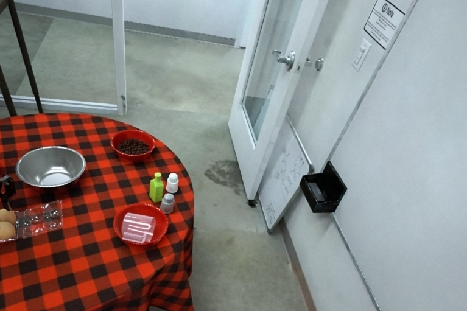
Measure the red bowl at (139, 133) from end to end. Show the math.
Physical span: about 15.9 cm
Opposite edges: (111, 145), (154, 145)
Span in pixels = 154 - 111 = 43 px
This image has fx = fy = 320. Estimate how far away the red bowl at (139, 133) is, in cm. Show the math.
Distance = focal length * physical span / span in pixels = 320 * 15.9 / 43 = 118.3 cm
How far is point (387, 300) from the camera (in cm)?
120.6
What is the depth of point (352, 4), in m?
1.454
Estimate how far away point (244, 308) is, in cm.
172.6
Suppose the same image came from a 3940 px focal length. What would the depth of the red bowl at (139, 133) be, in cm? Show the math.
Distance = focal length * physical span / span in pixels = 3940 * 15.9 / 43 = 1456.9 cm
